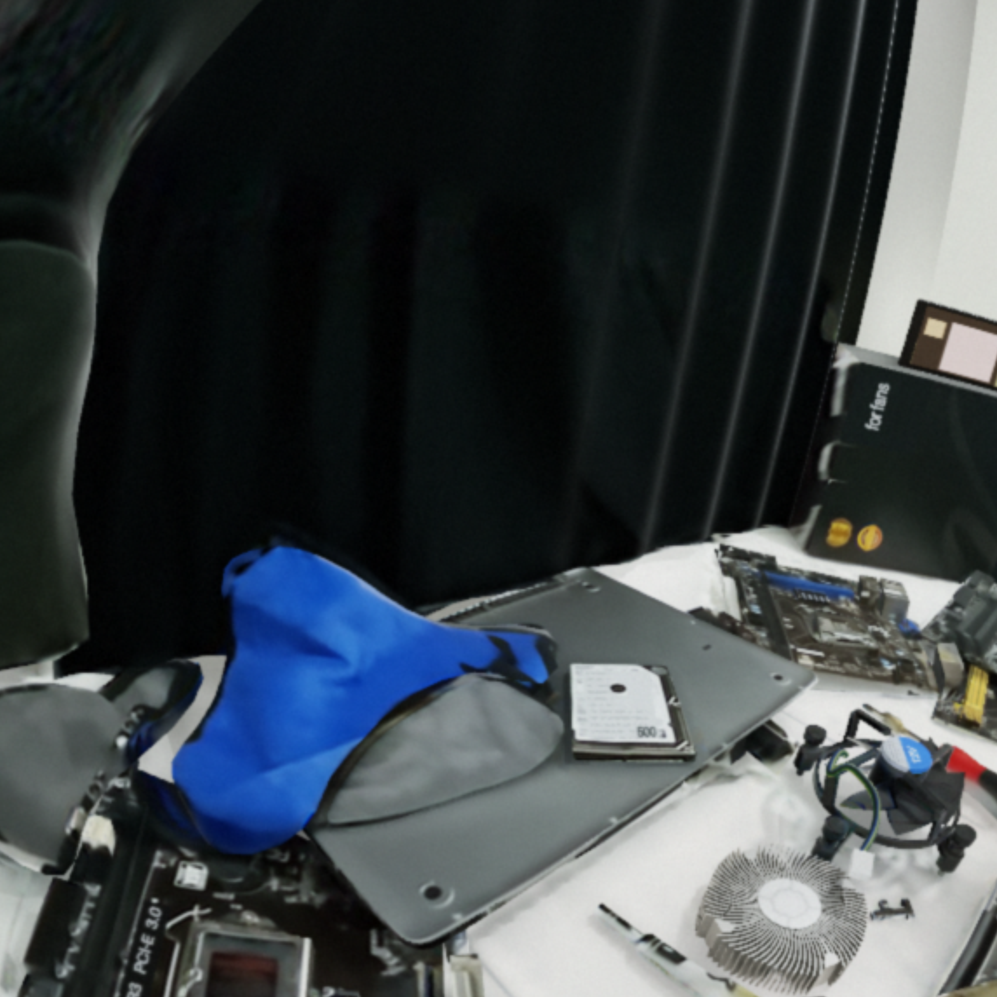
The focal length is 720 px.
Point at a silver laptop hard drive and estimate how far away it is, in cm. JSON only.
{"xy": [628, 706], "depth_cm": 41.7}
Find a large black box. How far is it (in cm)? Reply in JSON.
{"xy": [902, 440], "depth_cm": 74.8}
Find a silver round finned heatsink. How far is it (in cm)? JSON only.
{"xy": [786, 914], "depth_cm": 30.7}
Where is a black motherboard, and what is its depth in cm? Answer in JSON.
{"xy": [853, 623], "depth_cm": 63.1}
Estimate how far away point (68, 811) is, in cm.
26.3
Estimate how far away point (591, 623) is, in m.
0.53
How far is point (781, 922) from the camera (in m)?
0.30
